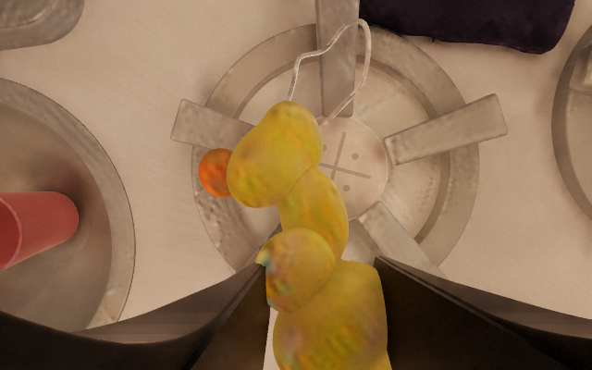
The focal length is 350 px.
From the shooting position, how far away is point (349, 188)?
155 mm

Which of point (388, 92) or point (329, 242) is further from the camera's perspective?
point (388, 92)

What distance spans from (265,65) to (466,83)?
9.5 cm

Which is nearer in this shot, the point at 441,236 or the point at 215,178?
the point at 215,178

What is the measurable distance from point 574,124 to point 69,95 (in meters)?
0.233

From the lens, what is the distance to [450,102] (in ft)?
0.517

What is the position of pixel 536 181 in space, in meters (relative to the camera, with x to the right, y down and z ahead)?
(0.115, -0.002, 0.169)

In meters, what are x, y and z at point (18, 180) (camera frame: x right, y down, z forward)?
(-0.176, -0.003, 0.225)

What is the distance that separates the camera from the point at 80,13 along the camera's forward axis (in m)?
0.165

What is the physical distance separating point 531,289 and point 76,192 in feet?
0.874

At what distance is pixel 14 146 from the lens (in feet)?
0.694

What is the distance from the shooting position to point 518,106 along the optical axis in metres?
0.167

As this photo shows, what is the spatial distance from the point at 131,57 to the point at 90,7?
30 millimetres

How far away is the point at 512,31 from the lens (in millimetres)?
157

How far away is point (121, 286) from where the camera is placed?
0.172m

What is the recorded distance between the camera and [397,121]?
16.6 cm

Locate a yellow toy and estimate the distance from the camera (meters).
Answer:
(279, 156), 0.100 meters
